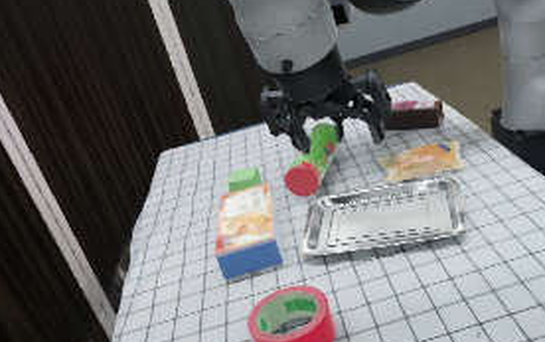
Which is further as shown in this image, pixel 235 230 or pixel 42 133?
pixel 42 133

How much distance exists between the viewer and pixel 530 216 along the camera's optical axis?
0.779 m

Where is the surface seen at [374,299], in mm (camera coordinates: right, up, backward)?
(135, -170, -720)

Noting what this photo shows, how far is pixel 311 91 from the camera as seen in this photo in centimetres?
57.0

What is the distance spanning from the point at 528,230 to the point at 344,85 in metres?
0.372

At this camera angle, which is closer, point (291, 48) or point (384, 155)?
point (291, 48)

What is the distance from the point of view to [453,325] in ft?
2.080

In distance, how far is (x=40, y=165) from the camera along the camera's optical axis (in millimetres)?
1455

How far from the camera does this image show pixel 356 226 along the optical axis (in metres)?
0.888

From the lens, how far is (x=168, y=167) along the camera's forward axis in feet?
4.595

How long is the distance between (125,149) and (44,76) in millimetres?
300

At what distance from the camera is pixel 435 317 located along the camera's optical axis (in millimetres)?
655

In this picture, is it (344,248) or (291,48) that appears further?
(344,248)

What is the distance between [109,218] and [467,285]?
116.6 centimetres

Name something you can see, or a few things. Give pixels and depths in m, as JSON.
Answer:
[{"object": "steel tray", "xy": [340, 226], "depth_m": 0.902}, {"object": "red tape roll", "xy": [297, 301], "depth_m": 0.719}, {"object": "green cylindrical snack can", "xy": [305, 167], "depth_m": 1.010}, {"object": "orange food packet", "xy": [429, 161], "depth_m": 0.979}]

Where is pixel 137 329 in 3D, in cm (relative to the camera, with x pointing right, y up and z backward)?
(-19.2, -22.8, -82.2)

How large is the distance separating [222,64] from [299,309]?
1290 mm

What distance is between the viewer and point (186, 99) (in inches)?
72.92
